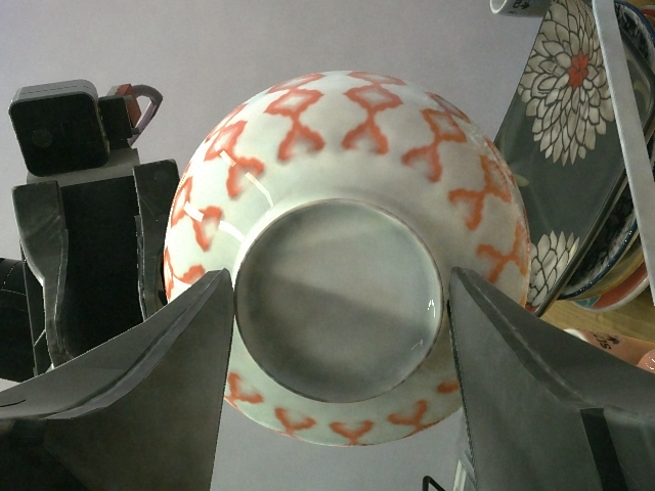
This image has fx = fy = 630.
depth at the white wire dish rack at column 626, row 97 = 27.7 centimeters
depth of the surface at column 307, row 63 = 69.9 centimeters
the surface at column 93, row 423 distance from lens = 6.9 centimeters
